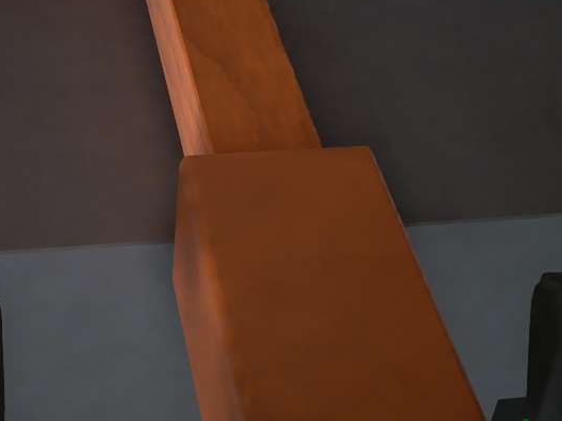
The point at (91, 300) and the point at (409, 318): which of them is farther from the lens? the point at (91, 300)
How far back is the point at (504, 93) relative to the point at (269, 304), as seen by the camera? 2.4 inches
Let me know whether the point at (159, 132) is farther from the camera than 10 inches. no
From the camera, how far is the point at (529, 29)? 7.1 inches
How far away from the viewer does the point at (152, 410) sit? 6.2 inches
